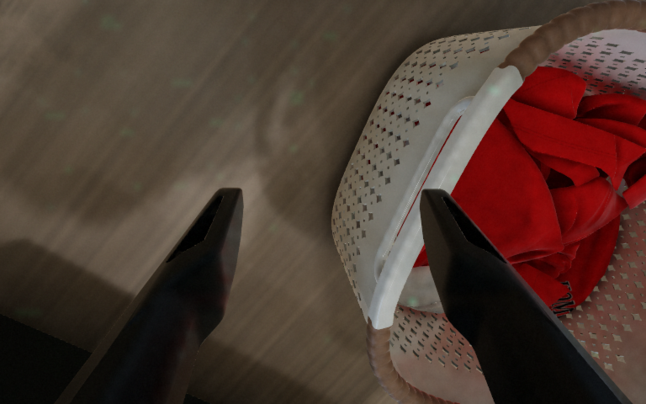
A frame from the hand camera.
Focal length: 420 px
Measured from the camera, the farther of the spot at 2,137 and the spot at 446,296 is the spot at 2,137.
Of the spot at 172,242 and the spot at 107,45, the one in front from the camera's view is the spot at 107,45.
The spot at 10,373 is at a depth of 23.6 centimeters.
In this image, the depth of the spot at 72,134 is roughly 26.9 centimeters.
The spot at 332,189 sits 32.9 centimeters from the camera.
